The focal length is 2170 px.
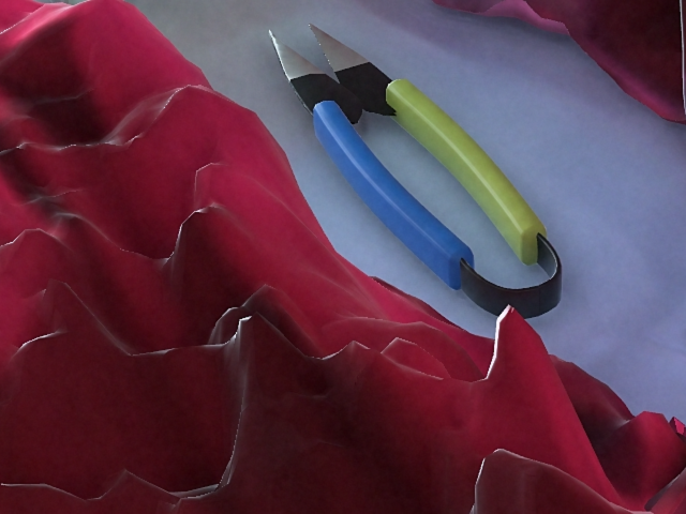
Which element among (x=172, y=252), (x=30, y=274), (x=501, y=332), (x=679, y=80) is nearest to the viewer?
(x=501, y=332)

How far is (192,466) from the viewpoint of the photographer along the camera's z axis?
28.6 cm

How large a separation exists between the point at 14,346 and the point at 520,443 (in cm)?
6.7

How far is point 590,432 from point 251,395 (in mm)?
85

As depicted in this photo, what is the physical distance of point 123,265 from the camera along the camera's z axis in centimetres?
30.2

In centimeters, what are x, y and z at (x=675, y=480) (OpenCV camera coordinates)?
(5.0, 3.4, 32.6)

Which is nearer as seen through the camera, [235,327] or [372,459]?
[372,459]

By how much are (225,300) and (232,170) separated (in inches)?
0.97

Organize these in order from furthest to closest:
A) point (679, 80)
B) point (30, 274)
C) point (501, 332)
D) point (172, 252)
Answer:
point (679, 80) > point (172, 252) > point (30, 274) > point (501, 332)

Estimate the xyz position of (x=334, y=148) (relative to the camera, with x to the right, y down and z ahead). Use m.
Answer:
(-0.002, -0.021, 0.422)

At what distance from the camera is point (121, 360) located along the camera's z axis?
0.28 m

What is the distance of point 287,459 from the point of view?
0.27 m

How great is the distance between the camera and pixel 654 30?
1.475 feet

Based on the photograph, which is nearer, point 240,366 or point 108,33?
point 240,366

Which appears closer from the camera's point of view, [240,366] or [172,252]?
[240,366]

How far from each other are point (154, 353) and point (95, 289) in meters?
0.02

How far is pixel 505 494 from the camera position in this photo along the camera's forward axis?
248mm

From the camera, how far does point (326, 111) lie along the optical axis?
0.43 metres

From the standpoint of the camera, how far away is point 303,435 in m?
0.27

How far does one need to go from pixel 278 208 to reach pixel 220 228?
1.9cm

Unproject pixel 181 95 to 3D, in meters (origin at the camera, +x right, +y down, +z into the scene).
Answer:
(-0.024, -0.024, 0.320)

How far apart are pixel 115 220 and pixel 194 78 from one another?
3.7 cm

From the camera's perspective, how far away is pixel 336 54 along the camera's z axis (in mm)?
453
